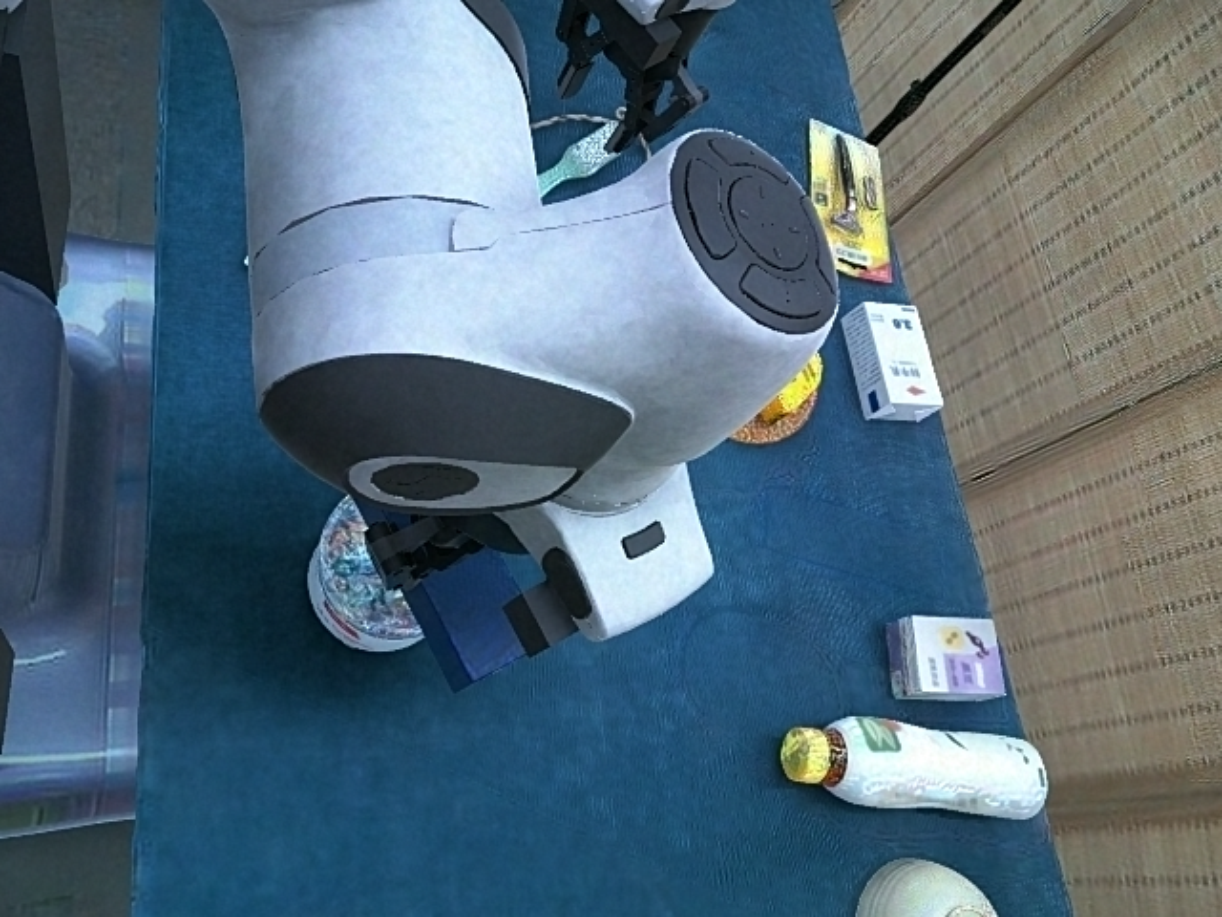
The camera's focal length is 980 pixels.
> width of the white bottle @ <892, 765>?
Options: 0.091m | 0.058m
0.058m
> Could you estimate how far the white bottle @ <892, 765> is from the camera?
Options: 0.722m | 0.238m | 0.137m | 0.415m
0.722m
> Can you tell how far the yellow razor package is from the camera?
Options: 0.361m | 0.511m | 0.724m | 1.025m
1.025m
